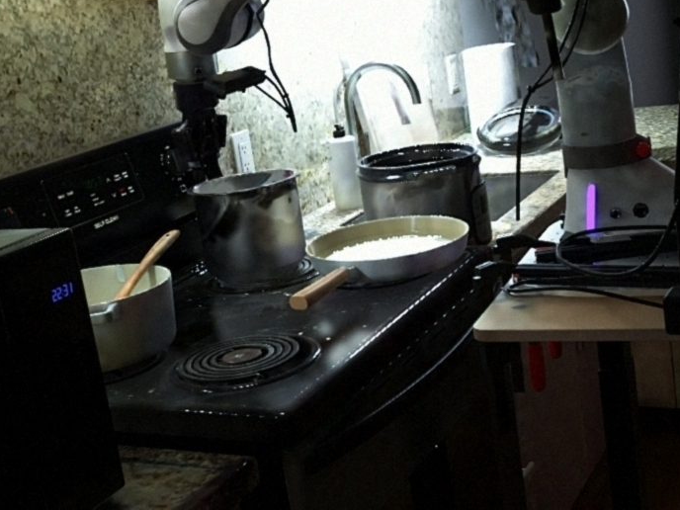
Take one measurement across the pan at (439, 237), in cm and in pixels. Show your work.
True size ≈ 29.0 cm
Opposite edges: (315, 270), (468, 225)
Size in pixels = √((468 - 315)² + (270 - 225)²) = 159 px
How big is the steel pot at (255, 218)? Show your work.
True size ≈ 18.8 cm
Opposite edges: (199, 234), (302, 217)
Size in pixels = √((302 - 199)² + (234 - 217)²) = 104 px
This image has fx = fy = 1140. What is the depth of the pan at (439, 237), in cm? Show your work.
Depth = focal length · true size / size in pixels = 1140 · 29.0 / 159 = 207.9 cm
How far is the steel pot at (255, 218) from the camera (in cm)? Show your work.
Depth = focal length · true size / size in pixels = 1140 · 18.8 / 104 = 206.1 cm
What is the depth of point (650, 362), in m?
3.182
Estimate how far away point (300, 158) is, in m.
2.811
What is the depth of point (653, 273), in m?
1.547
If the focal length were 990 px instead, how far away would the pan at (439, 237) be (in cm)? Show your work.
Depth = focal length · true size / size in pixels = 990 · 29.0 / 159 = 180.6 cm
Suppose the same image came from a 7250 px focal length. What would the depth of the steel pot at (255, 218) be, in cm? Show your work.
Depth = focal length · true size / size in pixels = 7250 · 18.8 / 104 = 1310.6 cm
